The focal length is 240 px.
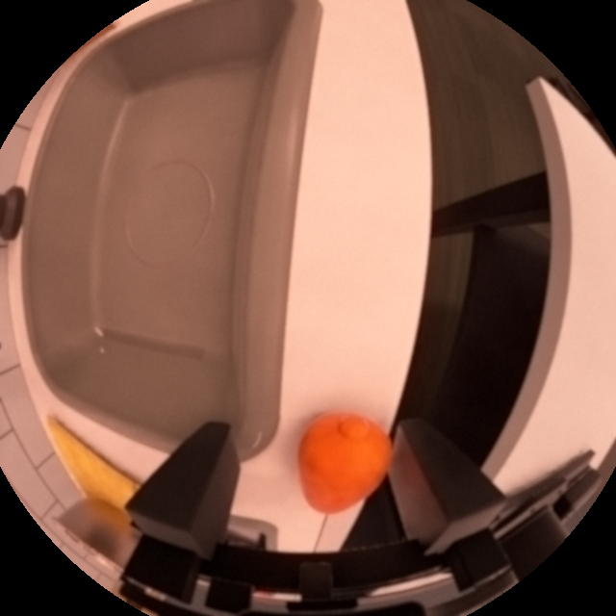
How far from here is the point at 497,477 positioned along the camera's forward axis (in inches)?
3.93

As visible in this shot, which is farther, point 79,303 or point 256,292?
point 79,303

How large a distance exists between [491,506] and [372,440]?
0.041m

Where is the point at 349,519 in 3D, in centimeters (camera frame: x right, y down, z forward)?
(2.5, 12.5, 10.1)

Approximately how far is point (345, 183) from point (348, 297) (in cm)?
3.8

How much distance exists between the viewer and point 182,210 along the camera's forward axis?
11.9 centimetres

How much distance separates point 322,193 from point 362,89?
5.0cm

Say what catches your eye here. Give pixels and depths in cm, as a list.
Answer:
- yellow cloth (99, 477): 9.3 cm
- orange toy food (355, 467): 5.5 cm

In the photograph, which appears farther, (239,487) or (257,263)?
(239,487)

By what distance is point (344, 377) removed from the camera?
8.2cm

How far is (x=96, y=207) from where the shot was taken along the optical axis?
114mm

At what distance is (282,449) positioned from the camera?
90mm

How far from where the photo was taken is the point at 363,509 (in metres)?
0.380

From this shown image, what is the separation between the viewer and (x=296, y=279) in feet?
0.250

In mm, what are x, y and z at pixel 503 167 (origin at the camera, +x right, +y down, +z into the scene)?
(655, -469, 507)

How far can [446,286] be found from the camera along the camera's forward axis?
589mm

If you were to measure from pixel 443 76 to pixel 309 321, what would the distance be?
1004 millimetres

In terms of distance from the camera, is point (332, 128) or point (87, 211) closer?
point (332, 128)
